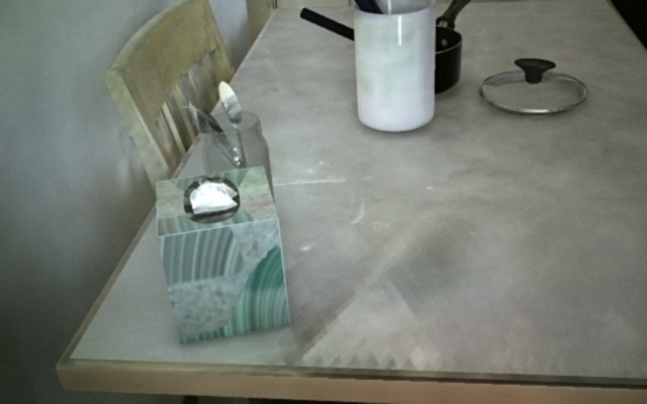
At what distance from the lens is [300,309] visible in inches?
30.45

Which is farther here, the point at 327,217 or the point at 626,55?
the point at 626,55

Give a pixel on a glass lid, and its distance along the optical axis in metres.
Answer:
[538, 85], 1.173 metres

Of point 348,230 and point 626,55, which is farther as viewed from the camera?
point 626,55

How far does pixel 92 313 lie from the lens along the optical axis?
0.790m

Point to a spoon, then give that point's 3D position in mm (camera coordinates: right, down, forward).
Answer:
(230, 108), at (-109, -110, 873)

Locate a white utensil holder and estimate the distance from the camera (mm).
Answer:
(400, 35), 1038 mm

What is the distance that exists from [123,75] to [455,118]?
0.502 m

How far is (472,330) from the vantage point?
72.8cm

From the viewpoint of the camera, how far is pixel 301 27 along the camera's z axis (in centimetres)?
160.6

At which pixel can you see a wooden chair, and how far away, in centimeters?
[169,40], 123.6 centimeters

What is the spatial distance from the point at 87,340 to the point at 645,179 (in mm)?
709

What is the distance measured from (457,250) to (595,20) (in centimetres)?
89.5

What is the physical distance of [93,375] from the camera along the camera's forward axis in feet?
2.364

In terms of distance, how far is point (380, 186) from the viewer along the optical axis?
0.986 meters

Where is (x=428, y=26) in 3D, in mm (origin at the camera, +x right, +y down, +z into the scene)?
(149, -249, 1051)

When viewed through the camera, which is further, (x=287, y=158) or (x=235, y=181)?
(x=287, y=158)

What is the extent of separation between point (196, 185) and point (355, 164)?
0.341 meters

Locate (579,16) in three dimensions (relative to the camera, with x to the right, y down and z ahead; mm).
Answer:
(536, -388, 1548)

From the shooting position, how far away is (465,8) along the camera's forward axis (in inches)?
64.93

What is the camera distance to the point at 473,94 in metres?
1.232

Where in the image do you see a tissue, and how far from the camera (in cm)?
(204, 194), 70.6 cm
